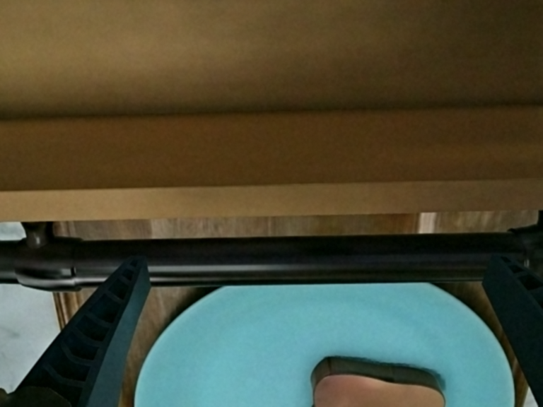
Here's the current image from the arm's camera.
### How far am I from the point at (538, 124), measured at the fingertips?
A) 8 cm
B) 44 cm
C) 25 cm
D) 14 cm
D

### How far forward must the end effector still travel before its fingertips come level with the point at (310, 13)?
A) 20 cm
B) 13 cm
C) 29 cm
B

### Is 6 cm more than the distance from the fingertips to the point at (211, 50)?
A) No
B) Yes
A

